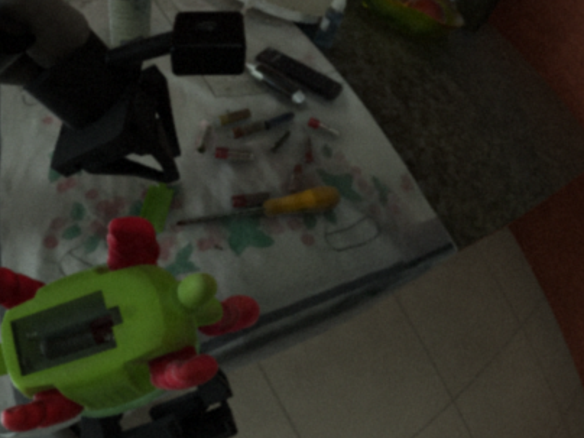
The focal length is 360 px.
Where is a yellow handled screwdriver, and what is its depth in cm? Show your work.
Location: (311, 198)
Edge pixels: (176, 223), (341, 195)
Size in the image = √((341 - 176)² + (223 - 195)²) = 167 px
Physical size ≈ 19.7 cm
Depth = focal length × physical size / size in the image = 360 × 19.7 / 167 = 42.5 cm
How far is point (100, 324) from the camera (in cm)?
17.7
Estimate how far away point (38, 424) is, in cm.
13.5
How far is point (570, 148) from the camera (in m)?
0.767
